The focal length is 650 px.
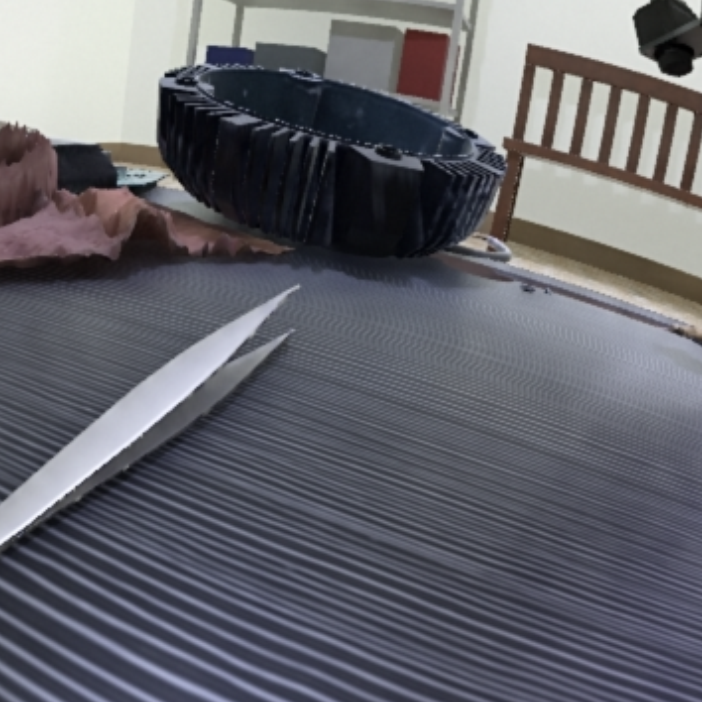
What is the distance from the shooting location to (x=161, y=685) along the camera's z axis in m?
0.058

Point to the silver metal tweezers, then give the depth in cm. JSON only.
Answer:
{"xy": [199, 371], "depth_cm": 11.3}

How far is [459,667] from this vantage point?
0.230 ft

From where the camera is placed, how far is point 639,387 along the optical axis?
0.198 metres

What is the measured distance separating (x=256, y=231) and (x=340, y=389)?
0.611 ft

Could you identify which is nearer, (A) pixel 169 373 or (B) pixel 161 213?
(A) pixel 169 373

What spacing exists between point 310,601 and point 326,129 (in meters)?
0.366

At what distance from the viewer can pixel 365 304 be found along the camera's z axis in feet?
0.706

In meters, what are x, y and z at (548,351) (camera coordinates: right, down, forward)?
(0.066, -0.001, 0.210)

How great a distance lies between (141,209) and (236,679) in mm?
171

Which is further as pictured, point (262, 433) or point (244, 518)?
point (262, 433)

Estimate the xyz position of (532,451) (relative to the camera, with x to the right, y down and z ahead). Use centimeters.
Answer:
(3.9, 2.0, 13.3)

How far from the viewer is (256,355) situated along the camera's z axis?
5.72 inches

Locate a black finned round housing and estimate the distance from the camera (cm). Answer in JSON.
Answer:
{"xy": [391, 181], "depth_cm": 25.9}

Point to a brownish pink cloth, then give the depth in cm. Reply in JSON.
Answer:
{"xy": [24, 197], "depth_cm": 21.9}

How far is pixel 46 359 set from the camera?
0.411 ft

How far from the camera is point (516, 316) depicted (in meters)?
0.249

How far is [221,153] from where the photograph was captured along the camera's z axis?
10.26 inches

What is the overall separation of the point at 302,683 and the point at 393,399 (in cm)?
8.5
